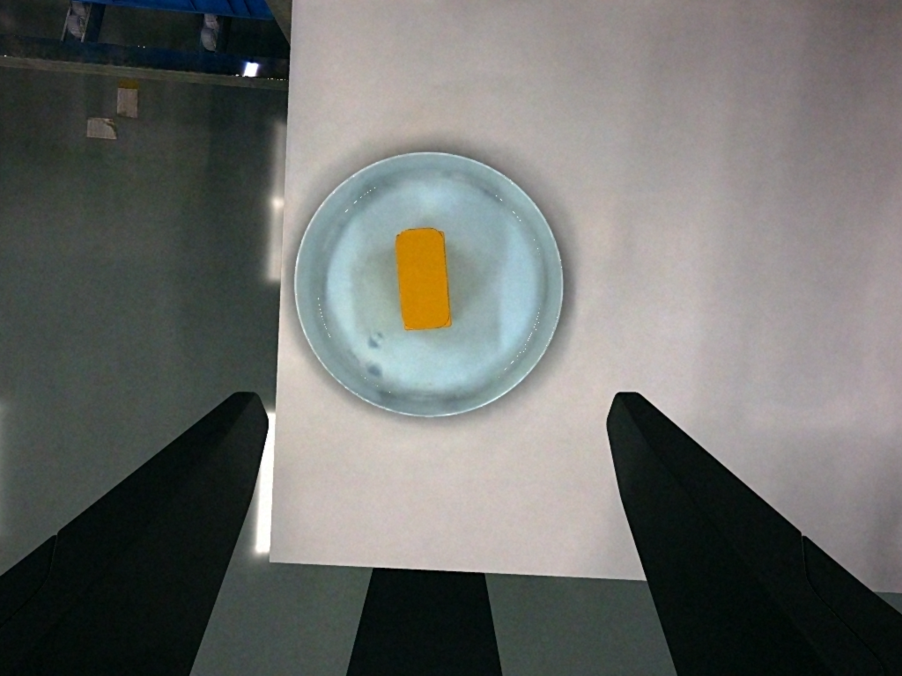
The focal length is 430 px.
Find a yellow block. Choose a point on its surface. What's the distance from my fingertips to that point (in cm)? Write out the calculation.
Where the fingertips would meet: pixel (437, 409), depth ≈ 8.9 cm
Yellow block: pixel (418, 304), depth ≈ 25.6 cm
Ahead = object depth − fingertip depth = 25.6 − 8.9 = 16.7 cm
Right of the fingertips ≈ -1.7 cm
Down from the fingertips ≈ -3.5 cm
Straight-line distance = √(ahead² + right² + down²) = √(16.7² + (-1.7)² + (-3.5)²) = 17.1 cm
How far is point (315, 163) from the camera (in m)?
0.306
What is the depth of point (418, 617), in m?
0.452
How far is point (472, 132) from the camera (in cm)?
30.7
